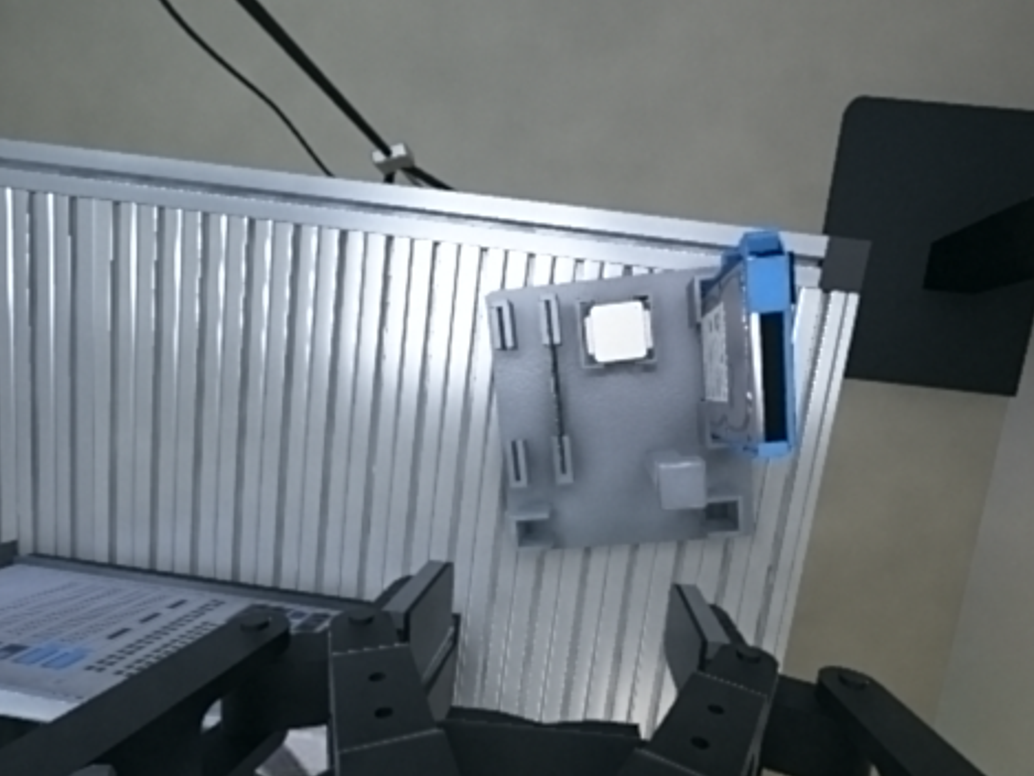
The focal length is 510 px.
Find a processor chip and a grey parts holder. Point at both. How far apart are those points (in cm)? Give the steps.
Processor chip: pixel (609, 333), depth ≈ 40.2 cm
Grey parts holder: pixel (609, 479), depth ≈ 43.5 cm
Offset in the image plane ≈ 11.6 cm
Depth offset = 43.5 - 40.2 = 3.3 cm
Total distance = sqrt(offset in the image plane^2 + depth offset^2) = sqrt(11.6^2 + 3.3^2) = 12.1 cm
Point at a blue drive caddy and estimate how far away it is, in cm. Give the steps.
Pixel: (735, 318)
Edge pixels: (746, 232), (746, 451)
Size in the image = 451 - 232 = 219 px
Actual size ≈ 11.8 cm
Depth = focal length * actual size / size in the image = 510 * 11.8 / 219 = 27.5 cm
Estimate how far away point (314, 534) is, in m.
0.464
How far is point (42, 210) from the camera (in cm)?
44.1
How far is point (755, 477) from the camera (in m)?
0.432
